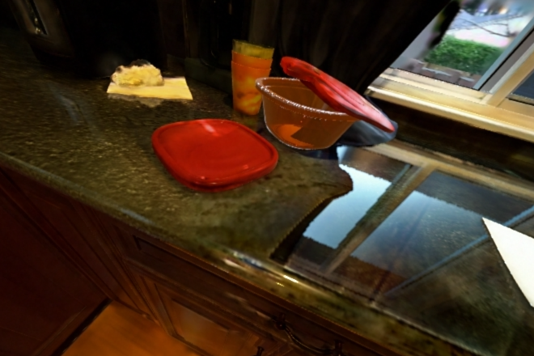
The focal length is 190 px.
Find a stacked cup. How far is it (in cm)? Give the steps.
Location: (256, 48)
Endpoints: (233, 45), (272, 54)
Span in the image = sqrt((272 - 233)^2 + (54 - 45)^2) = 40 px
Actual span: about 7.2 cm
Distance from the camera = focal length * actual span / span in the image = 190 * 7.2 / 40 = 34.2 cm
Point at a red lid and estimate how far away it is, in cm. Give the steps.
Location: (229, 150)
Endpoints: (159, 159), (275, 150)
Span in the image = sqrt((275 - 159)^2 + (159 - 150)^2) = 116 px
Actual span: about 16.0 cm
Distance from the camera = focal length * actual span / span in the image = 190 * 16.0 / 116 = 26.2 cm
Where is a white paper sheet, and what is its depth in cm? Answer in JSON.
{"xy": [529, 260], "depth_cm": 22.5}
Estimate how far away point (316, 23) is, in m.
0.422
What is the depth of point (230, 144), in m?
0.284
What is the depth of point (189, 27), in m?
0.470
